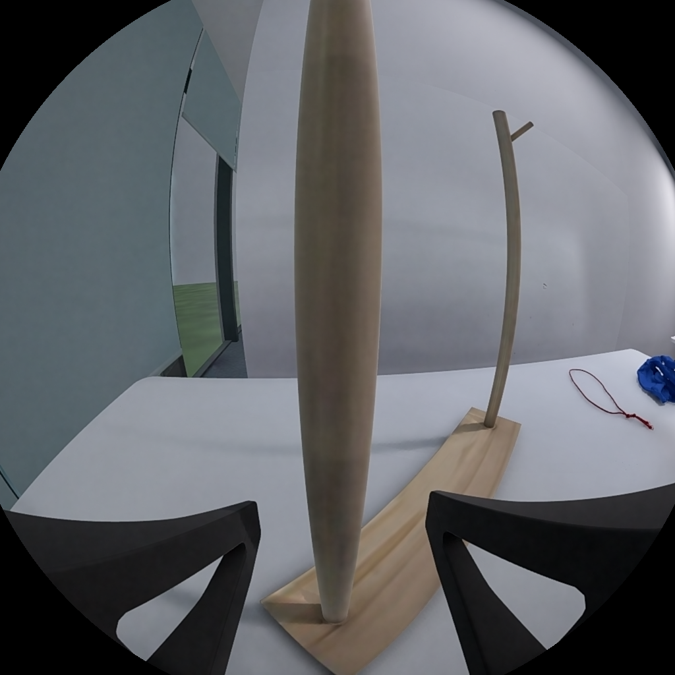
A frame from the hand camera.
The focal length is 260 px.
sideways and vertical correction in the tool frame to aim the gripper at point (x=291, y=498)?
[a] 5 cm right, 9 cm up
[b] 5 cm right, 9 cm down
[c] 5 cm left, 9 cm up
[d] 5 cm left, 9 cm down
d

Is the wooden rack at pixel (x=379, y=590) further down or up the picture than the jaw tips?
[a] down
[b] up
a

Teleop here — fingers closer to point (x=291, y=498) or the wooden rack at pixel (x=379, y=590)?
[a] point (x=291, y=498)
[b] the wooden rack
b

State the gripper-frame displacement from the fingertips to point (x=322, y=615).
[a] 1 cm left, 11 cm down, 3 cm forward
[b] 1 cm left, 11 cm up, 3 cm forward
a

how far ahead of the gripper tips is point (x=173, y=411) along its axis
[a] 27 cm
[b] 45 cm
a

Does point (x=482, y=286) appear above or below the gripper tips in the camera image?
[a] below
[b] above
b

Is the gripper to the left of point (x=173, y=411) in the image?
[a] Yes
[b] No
b

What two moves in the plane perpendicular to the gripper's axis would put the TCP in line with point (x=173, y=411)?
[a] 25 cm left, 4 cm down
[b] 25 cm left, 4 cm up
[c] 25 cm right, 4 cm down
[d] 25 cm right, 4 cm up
a

